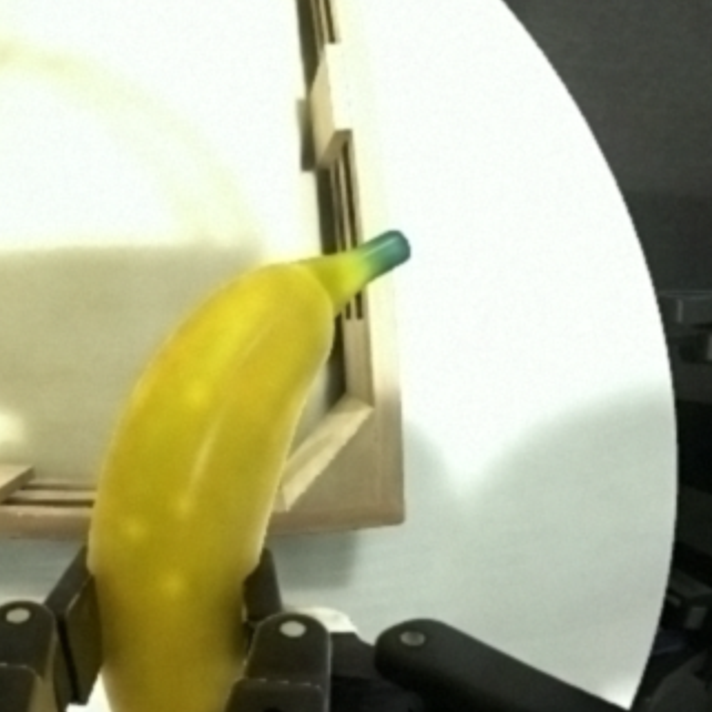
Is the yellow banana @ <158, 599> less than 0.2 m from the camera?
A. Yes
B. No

A

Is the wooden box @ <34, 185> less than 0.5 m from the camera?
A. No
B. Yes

B

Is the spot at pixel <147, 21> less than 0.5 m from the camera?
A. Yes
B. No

A

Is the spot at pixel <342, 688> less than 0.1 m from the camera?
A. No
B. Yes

B

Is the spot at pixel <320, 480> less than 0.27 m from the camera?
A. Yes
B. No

A

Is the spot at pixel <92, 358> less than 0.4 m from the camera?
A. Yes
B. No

A

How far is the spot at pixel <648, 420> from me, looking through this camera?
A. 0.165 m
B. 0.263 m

B

